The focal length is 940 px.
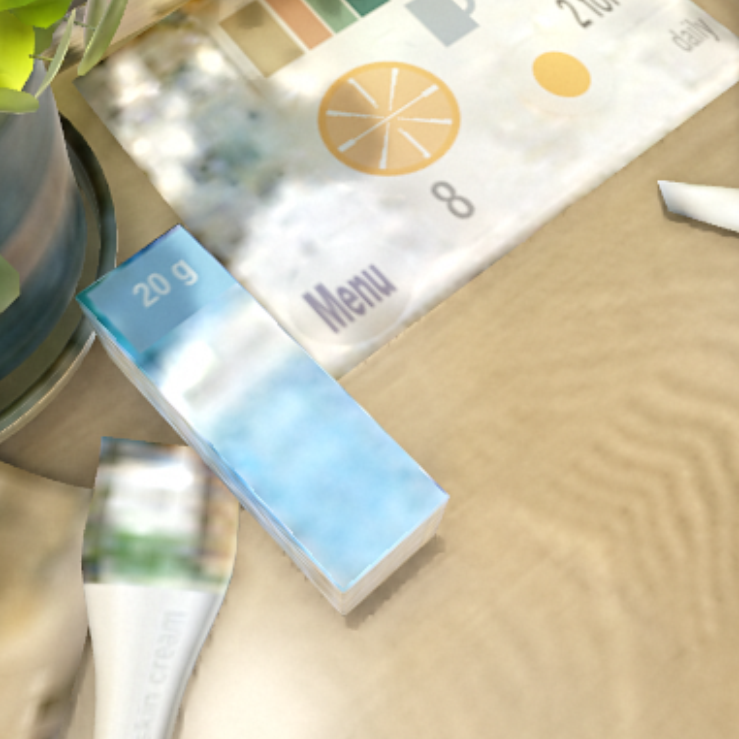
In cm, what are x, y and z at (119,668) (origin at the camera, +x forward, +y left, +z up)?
(24.9, 6.8, -8.1)

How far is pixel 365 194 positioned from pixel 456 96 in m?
0.06

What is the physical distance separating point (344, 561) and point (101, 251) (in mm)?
130

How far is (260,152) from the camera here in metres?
0.34

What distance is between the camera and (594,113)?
35.0 cm

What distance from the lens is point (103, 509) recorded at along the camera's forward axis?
27.1 centimetres

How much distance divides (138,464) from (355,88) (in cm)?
16.2

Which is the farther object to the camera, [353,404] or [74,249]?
[74,249]

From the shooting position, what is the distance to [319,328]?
30.8 cm

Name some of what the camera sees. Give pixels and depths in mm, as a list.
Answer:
- small white tube (179, 526): 272 mm
- white paper menu (346, 183): 332 mm

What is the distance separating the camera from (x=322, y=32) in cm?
36.1

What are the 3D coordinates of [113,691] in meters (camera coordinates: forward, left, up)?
(0.245, 0.068, -0.086)

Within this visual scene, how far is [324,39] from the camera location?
35.9 centimetres

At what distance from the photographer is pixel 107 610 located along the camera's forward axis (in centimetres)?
25.8

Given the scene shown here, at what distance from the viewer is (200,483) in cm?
28.1

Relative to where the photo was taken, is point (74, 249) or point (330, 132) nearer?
point (74, 249)

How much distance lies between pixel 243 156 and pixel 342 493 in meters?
0.15
